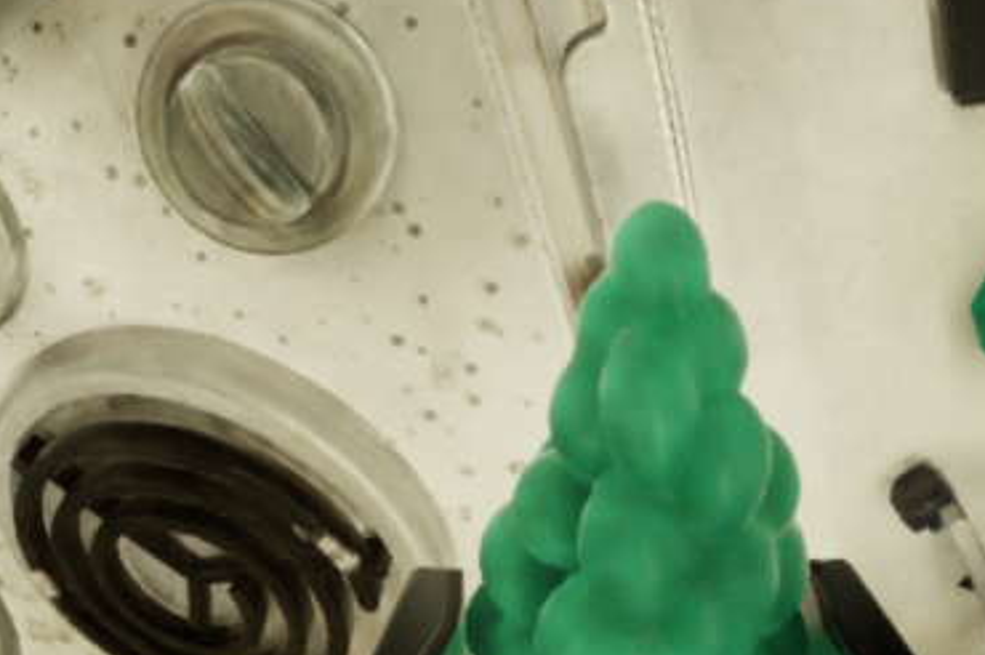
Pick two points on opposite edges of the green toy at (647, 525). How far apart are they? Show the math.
Physical size ≈ 3.3 cm
Endpoints: (487, 525), (798, 525)
Size in pixels = 798 - 487 = 311 px
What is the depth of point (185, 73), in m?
0.151
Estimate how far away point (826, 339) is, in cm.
83.9
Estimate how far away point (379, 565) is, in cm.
18.9
